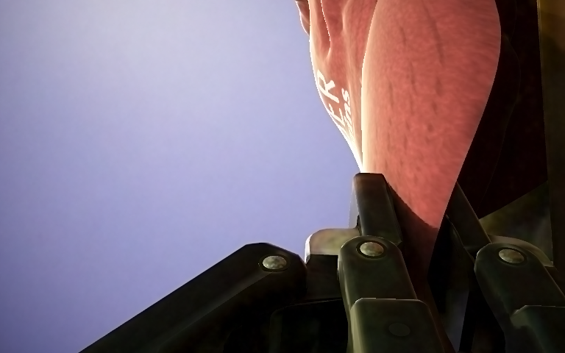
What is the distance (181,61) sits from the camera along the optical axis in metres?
0.694

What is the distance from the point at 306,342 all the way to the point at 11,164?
0.788 meters

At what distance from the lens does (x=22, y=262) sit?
0.856m

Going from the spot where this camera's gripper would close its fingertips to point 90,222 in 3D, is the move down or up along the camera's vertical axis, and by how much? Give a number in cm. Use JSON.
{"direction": "down", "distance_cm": 4.6}

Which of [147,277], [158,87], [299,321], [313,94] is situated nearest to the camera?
[299,321]

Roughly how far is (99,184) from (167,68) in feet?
0.549

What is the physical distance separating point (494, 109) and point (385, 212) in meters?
0.142

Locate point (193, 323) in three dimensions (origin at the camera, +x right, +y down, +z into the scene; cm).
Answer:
(-1.3, 2.2, 10.0)

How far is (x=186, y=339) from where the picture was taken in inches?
3.81

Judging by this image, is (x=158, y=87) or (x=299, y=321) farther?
(x=158, y=87)

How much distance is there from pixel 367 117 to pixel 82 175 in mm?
651

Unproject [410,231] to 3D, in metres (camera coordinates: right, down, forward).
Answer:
(0.028, 0.012, 0.147)

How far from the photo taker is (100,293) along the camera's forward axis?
2.645 ft

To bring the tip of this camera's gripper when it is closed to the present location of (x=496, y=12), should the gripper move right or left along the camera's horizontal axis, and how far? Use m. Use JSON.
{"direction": "right", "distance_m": 0.019}

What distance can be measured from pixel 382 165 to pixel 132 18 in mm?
599

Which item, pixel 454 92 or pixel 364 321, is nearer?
pixel 364 321

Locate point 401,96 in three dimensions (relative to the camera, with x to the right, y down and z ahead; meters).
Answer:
(0.029, -0.019, 0.165)

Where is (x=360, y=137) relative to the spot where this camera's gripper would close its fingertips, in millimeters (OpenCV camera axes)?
(-5, -21, 49)

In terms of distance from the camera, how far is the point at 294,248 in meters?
0.676

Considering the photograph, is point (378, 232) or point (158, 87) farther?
point (158, 87)

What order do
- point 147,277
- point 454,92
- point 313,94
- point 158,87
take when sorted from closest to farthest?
point 454,92 < point 313,94 < point 158,87 < point 147,277

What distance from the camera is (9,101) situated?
0.812 meters

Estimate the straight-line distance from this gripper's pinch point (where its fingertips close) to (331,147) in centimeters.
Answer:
46.9

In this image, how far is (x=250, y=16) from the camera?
0.649 meters

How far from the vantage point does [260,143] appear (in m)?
0.671

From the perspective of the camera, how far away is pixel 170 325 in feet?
0.330

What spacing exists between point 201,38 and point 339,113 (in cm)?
46.6
